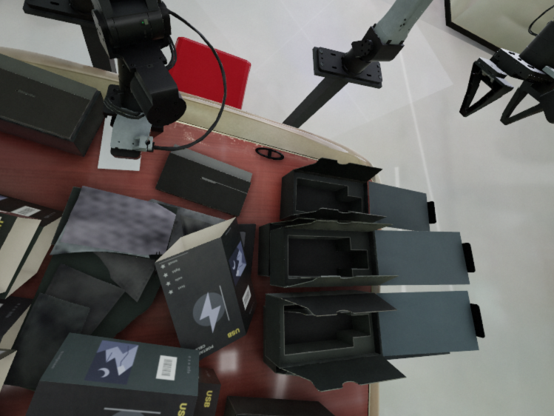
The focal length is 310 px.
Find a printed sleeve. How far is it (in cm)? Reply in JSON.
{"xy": [188, 275], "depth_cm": 45.7}
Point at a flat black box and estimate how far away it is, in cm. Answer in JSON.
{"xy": [200, 177], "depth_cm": 59.4}
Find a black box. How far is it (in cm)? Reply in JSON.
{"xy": [336, 341], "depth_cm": 53.1}
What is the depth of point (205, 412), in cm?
44.2
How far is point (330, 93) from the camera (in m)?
0.93
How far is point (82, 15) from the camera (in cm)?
59.7
